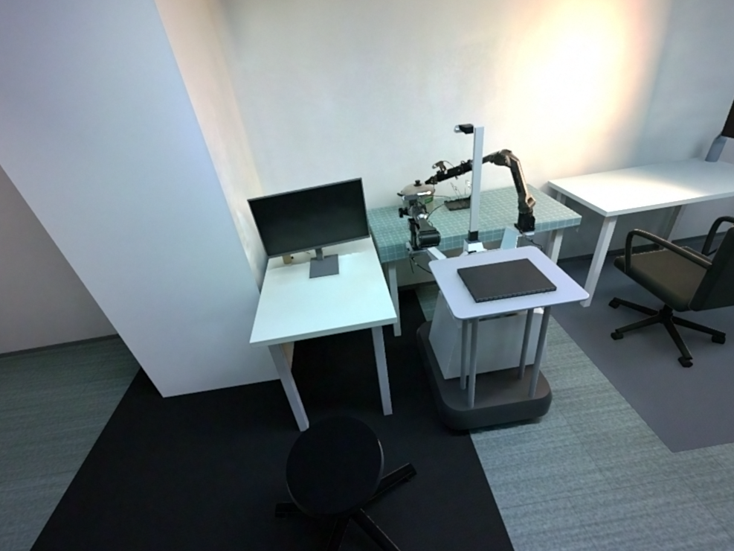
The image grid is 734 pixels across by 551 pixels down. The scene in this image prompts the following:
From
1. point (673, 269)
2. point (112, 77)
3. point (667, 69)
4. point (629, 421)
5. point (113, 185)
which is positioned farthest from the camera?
point (667, 69)

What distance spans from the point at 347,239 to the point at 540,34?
1644 millimetres

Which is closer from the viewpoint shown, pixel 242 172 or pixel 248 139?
pixel 242 172

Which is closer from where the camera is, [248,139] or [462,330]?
[462,330]

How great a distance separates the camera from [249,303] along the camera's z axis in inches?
71.11

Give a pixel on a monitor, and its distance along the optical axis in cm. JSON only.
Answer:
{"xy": [333, 211], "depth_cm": 164.0}

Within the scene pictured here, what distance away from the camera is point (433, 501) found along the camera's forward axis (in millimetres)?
1466

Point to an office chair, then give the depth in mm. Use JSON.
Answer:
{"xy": [675, 266], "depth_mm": 1910}

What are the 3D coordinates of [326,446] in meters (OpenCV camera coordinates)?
(-0.146, 0.619, 1.225)

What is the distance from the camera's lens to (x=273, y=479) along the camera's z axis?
162.3cm

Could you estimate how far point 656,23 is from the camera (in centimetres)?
197.1

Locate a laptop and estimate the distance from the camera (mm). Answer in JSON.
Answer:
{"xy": [480, 286], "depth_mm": 1344}

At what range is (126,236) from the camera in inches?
60.59

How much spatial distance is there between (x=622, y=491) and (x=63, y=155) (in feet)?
8.769

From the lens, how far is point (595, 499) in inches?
55.24

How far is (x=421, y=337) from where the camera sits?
204.0 cm

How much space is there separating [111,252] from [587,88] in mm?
2859

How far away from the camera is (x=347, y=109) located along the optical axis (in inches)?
79.25

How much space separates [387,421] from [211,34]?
2.138m

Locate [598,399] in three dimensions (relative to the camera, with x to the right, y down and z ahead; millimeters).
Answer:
(1226, 655, 1774)
